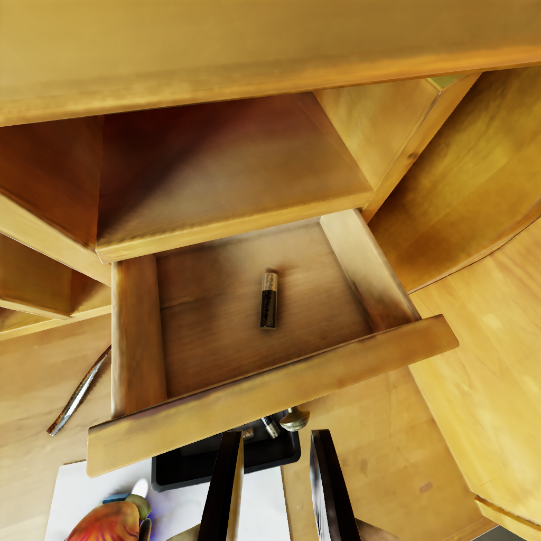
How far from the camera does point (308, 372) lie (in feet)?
0.39

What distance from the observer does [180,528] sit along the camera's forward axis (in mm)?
256

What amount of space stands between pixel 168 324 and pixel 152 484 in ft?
0.65

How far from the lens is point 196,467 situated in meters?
0.26

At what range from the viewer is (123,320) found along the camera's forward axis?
0.13 m

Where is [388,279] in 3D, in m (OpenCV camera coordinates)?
(0.085, 0.007, 0.154)

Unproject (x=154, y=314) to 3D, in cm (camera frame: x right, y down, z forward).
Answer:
(-9.7, 3.7, 17.8)

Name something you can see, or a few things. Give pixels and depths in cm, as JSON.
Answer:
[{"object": "metal spoon", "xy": [54, 428], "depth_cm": 28.7}]

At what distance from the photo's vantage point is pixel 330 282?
0.688ft

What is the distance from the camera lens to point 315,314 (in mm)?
196

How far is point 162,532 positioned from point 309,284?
34.3 centimetres

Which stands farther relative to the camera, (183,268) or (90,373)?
(90,373)

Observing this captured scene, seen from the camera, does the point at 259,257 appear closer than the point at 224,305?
No

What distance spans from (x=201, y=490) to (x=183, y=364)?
0.23m

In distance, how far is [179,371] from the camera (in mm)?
172

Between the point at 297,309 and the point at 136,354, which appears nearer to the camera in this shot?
the point at 136,354

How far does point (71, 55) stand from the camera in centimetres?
1.8

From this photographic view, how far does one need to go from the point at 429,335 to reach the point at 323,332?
0.08 meters
